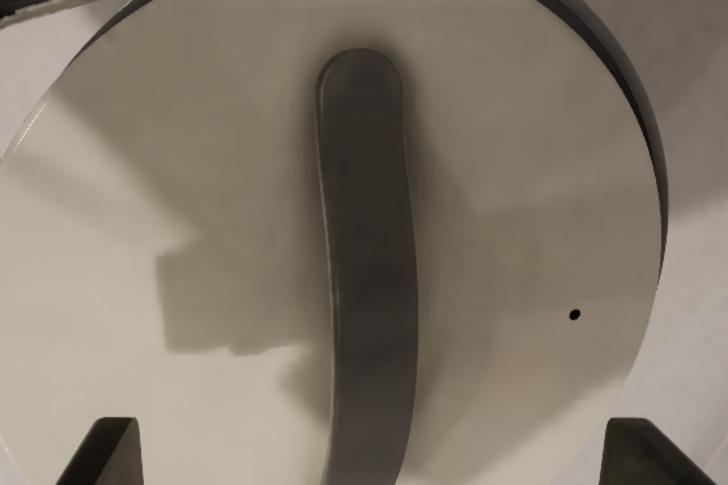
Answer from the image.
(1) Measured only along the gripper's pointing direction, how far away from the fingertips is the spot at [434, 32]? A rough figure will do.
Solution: roughly 2 inches
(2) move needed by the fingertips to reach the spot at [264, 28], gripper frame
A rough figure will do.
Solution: 1 inch to the left, 3 inches up, 2 inches forward
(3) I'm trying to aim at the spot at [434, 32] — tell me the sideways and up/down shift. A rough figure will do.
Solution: 1 inch to the right, 3 inches up
